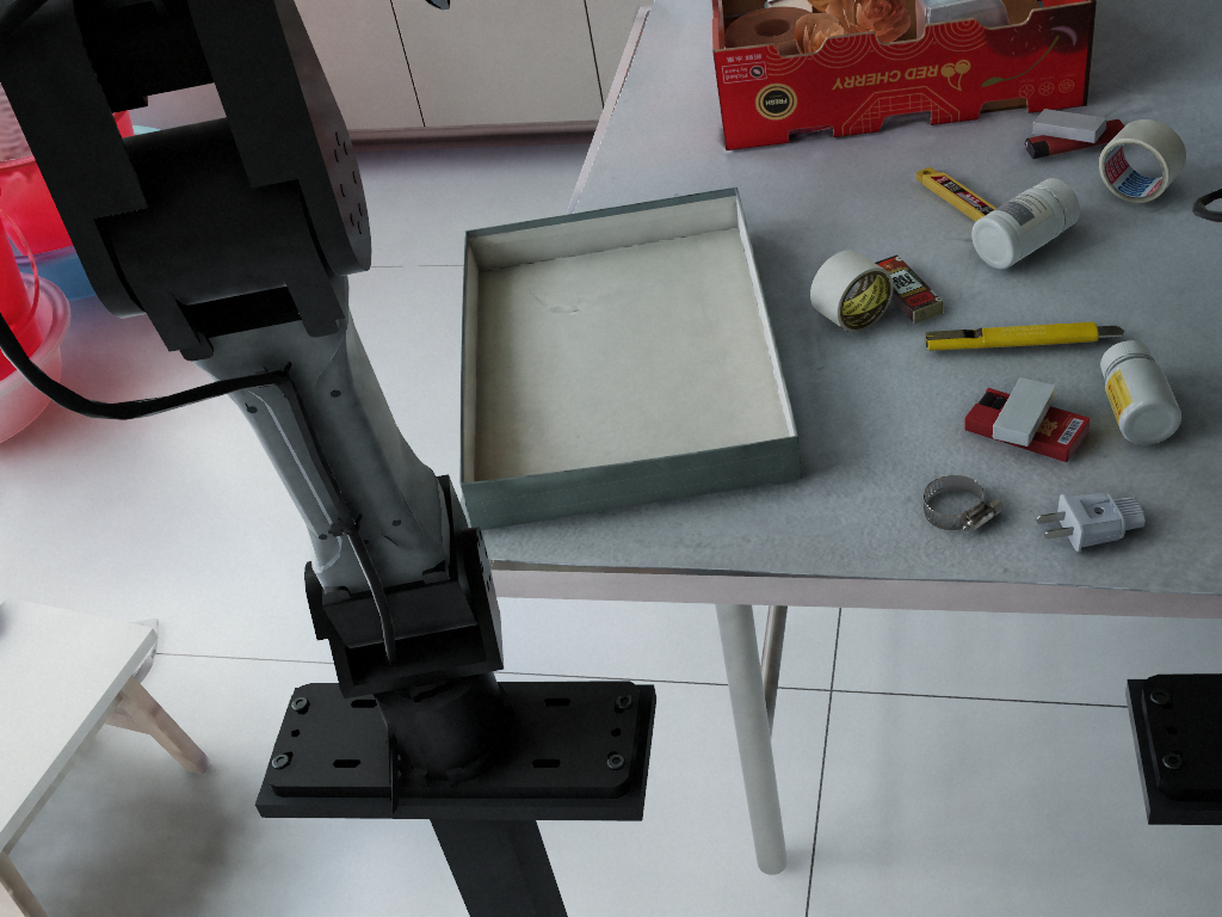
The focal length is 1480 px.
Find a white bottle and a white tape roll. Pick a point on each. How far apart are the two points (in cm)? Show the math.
White bottle: pixel (1147, 419), depth ≈ 90.4 cm
White tape roll: pixel (862, 309), depth ≈ 105.4 cm
Offset in the image plane ≈ 16.9 cm
Depth offset = 105.4 - 90.4 = 15.0 cm
Distance = sqrt(offset in the image plane^2 + depth offset^2) = sqrt(16.9^2 + 15.0^2) = 22.6 cm
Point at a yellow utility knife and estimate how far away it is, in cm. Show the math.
Location: (1092, 333)
Edges: (926, 340), (1124, 330)
Size in pixels = sqrt((1124 - 926)^2 + (340 - 330)^2) = 198 px
Actual size ≈ 13.0 cm
Depth = focal length * actual size / size in pixels = 1480 * 13.0 / 198 = 97.2 cm
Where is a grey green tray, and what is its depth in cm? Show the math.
Location: (610, 376)
Edges: (460, 382), (773, 332)
Size in pixels = sqrt((773 - 460)^2 + (382 - 332)^2) = 317 px
Actual size ≈ 22.4 cm
Depth = focal length * actual size / size in pixels = 1480 * 22.4 / 317 = 104.6 cm
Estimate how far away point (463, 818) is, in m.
0.78
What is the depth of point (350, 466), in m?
0.62
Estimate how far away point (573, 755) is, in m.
0.78
